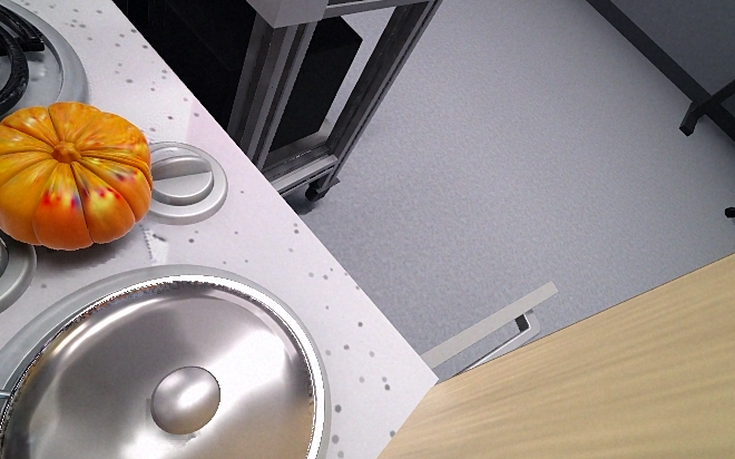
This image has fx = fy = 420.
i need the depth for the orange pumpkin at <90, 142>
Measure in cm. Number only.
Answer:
18.1
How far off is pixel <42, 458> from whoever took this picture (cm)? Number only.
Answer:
11.6
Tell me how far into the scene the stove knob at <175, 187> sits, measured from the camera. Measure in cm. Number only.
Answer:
22.4
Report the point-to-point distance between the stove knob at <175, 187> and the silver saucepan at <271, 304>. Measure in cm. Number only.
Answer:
9.6
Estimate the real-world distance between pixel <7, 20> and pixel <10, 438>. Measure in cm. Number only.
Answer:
21.7
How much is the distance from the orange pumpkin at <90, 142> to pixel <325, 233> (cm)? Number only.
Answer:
75.6
